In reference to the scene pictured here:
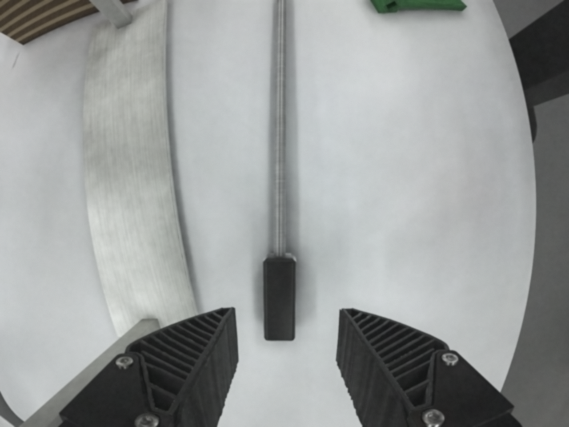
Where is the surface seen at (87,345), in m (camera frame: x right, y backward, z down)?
(-0.150, -0.149, 0.101)

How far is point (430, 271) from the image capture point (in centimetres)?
14.7

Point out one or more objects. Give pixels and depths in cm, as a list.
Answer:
- metal rod (282, 267): 12.8 cm

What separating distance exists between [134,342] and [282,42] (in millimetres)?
157

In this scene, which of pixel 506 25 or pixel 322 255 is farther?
pixel 506 25

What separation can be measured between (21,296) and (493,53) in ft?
1.46

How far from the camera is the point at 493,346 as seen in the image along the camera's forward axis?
0.15 m

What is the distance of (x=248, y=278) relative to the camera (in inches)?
5.75

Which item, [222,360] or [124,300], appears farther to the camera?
[124,300]

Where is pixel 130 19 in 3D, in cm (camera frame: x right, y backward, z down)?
(-10.6, -12.9, -13.3)

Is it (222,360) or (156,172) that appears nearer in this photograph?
(222,360)

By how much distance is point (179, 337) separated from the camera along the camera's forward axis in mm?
73

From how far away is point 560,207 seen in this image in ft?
2.96

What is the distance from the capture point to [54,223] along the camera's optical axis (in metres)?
0.14

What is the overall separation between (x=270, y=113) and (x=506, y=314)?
0.746 feet

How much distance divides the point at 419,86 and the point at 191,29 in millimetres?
151

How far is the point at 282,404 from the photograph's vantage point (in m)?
0.15

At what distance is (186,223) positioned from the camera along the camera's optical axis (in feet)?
0.47
